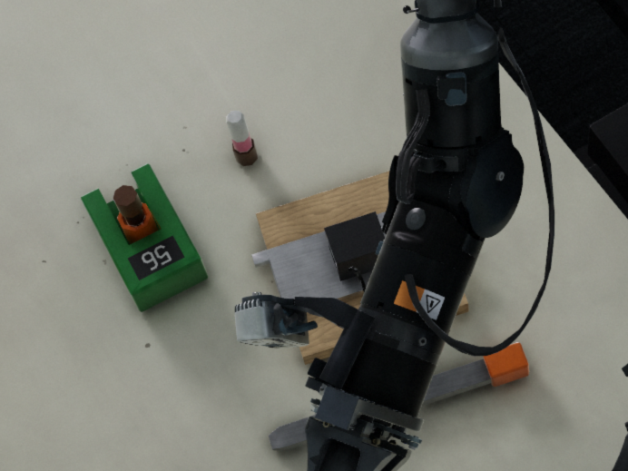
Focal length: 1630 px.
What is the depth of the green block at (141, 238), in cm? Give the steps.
Actual span ≈ 5.6 cm
Edges: (109, 255), (179, 219)
Apparent span = √((179 − 109)² + (255 − 219)²) = 79 px
Distance = focal length × actual span / apparent span = 1630 × 5.6 / 79 = 115.5 cm
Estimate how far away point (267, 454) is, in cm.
112.0
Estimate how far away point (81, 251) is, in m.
1.196
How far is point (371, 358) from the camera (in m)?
0.963
